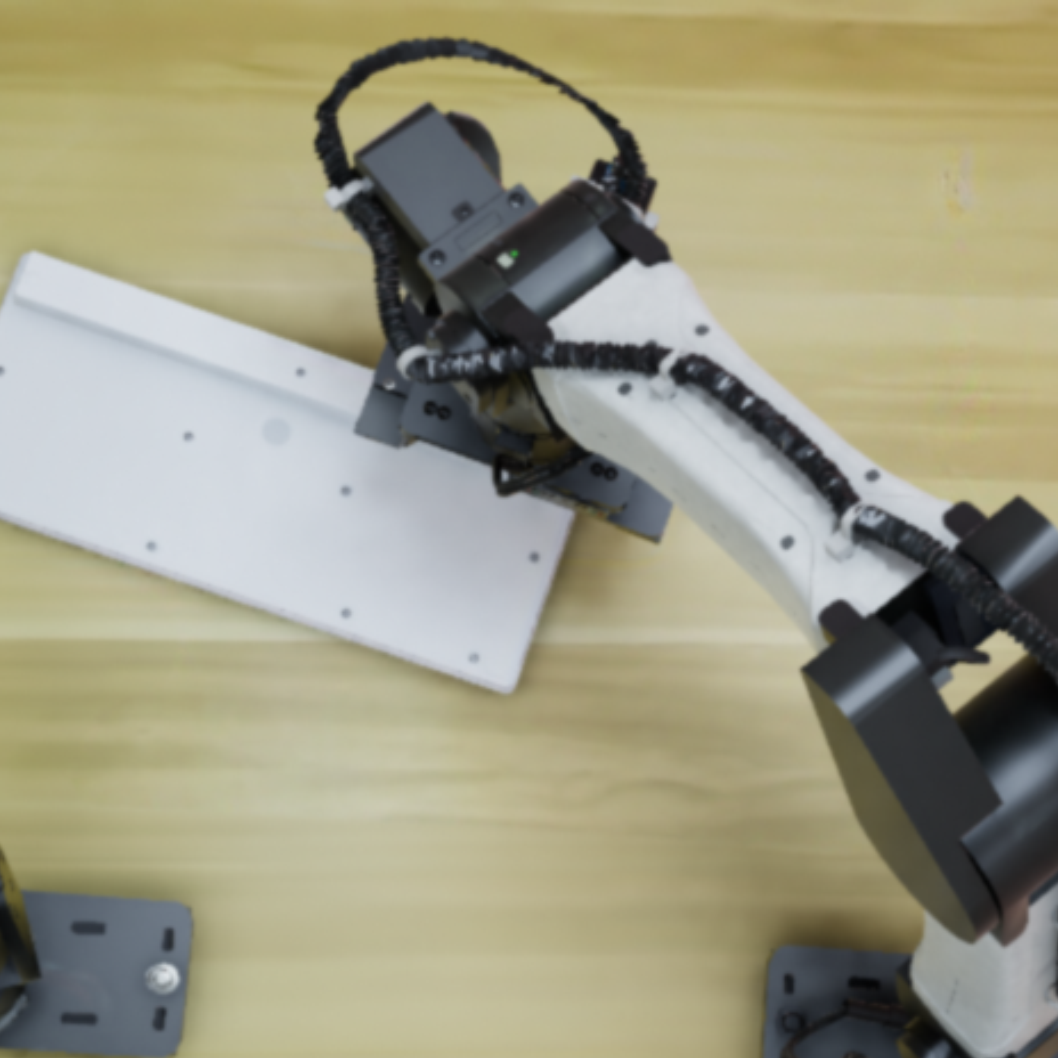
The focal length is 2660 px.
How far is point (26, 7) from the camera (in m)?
1.277
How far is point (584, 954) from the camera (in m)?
1.227
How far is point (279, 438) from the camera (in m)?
1.242
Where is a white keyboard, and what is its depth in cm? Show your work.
Pixel: (30, 443)
Edge pixels: (219, 594), (306, 346)
Span in pixels = sqrt((306 - 219)^2 + (594 - 346)^2) = 263 px
Real span: about 12.2 cm
Distance from the camera = focal length * real span / span in pixels = 2660 * 12.2 / 263 = 123.4 cm
